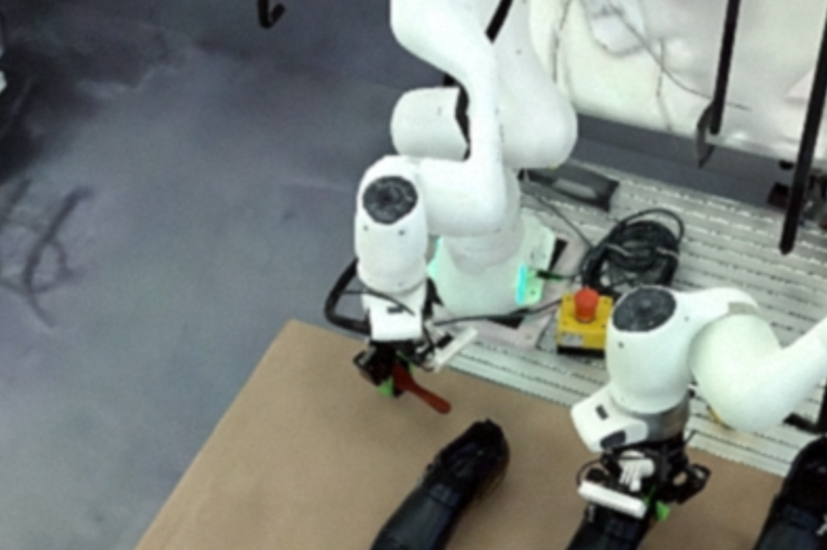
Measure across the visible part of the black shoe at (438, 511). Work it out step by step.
Actual size ≈ 7.7 cm
Endpoints: (411, 489), (457, 526)
Size in pixels = √((457 − 411)² + (526 − 489)²) = 59 px
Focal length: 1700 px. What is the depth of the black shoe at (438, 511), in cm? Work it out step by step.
Distance = focal length × actual size ÷ size in pixels = 1700 × 7.7 ÷ 59 = 221.9 cm
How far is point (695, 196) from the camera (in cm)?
275.4
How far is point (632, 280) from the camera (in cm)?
260.5
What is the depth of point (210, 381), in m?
3.645
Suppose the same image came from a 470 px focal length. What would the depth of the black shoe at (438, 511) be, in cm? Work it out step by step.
Distance = focal length × actual size ÷ size in pixels = 470 × 7.7 ÷ 59 = 61.3 cm
